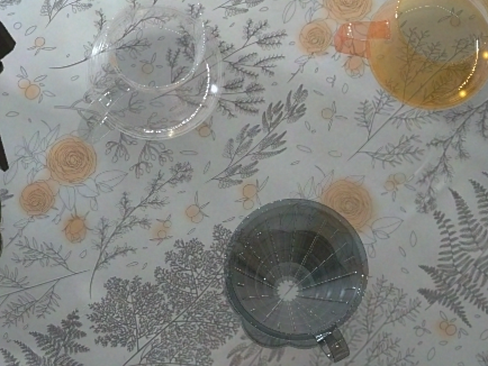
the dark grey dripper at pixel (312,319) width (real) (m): 0.11
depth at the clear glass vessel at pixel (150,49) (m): 1.47
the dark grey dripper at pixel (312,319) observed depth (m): 1.36
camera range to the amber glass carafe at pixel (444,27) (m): 1.48
